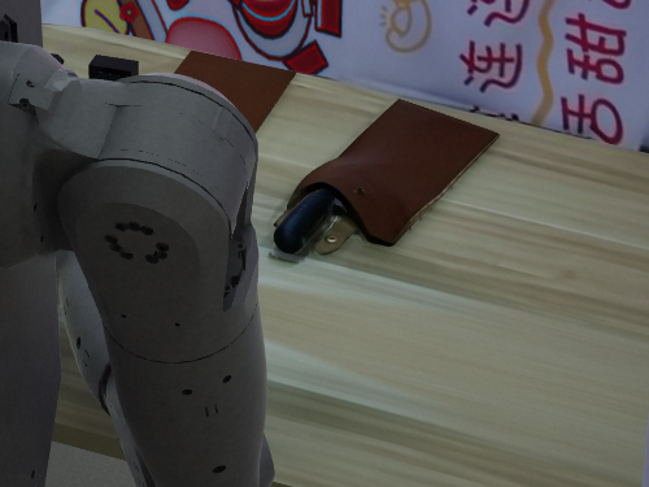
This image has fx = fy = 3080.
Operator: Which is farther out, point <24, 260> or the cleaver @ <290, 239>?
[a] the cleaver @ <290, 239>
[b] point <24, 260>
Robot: [a] the cleaver @ <290, 239>
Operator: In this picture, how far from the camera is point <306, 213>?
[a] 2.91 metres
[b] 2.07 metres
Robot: [a] 2.91 metres
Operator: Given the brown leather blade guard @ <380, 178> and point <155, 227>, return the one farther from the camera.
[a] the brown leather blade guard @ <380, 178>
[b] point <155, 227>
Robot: [a] the brown leather blade guard @ <380, 178>
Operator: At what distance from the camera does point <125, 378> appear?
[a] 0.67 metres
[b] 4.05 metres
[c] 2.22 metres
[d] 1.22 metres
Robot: [c] 2.22 metres
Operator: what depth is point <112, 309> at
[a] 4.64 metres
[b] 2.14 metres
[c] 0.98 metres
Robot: [b] 2.14 metres
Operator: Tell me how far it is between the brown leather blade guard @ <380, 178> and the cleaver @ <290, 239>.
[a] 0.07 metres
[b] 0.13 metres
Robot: [b] 0.13 metres
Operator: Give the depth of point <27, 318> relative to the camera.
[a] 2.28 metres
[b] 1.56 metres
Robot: [a] 2.28 metres
